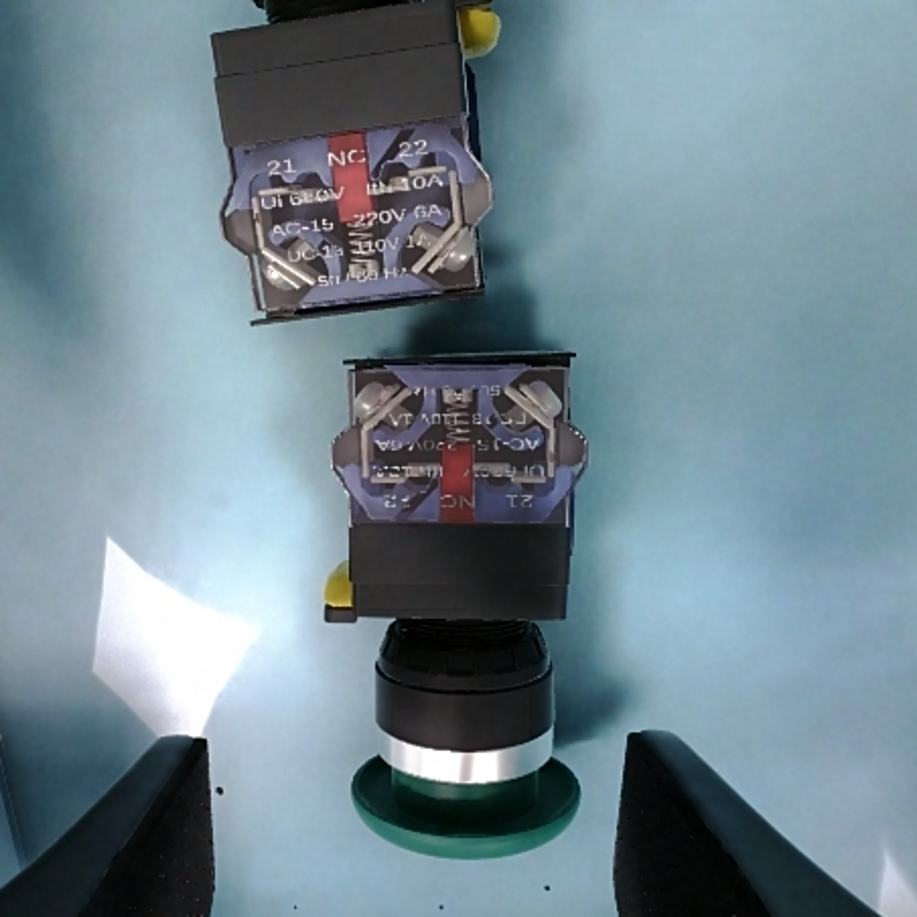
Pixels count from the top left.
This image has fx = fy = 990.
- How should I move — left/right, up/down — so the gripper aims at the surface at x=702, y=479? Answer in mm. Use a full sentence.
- Centering the claw on the surface at x=702, y=479 means moving it 48 mm to the right and 21 mm up.
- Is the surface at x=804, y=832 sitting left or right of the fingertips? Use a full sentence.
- Compared with the jaws, the surface at x=804, y=832 is off to the right.
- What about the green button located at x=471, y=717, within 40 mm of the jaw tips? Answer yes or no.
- Yes.
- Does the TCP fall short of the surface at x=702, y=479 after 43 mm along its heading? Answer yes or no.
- Yes.
